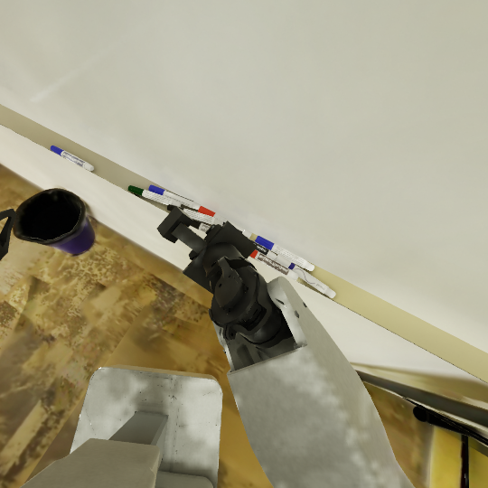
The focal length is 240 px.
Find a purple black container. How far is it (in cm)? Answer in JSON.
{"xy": [58, 224], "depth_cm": 137.4}
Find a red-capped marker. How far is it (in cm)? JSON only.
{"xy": [284, 272], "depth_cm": 51.2}
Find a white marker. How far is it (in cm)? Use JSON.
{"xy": [303, 276], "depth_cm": 51.2}
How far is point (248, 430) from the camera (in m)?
0.21
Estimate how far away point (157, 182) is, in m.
0.62
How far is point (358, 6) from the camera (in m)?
0.20
